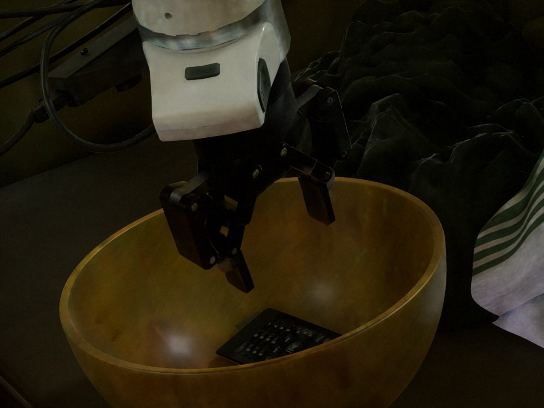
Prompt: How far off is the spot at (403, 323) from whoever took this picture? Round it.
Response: Depth: 0.92 m.

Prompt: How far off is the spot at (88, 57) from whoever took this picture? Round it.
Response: Depth: 0.91 m.

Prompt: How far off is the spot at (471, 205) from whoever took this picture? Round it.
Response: Depth: 1.14 m.

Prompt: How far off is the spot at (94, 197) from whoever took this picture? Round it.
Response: Depth: 1.44 m.

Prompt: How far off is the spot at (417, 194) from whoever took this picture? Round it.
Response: Depth: 1.14 m.

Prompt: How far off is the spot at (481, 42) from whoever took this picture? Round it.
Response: Depth: 1.35 m.

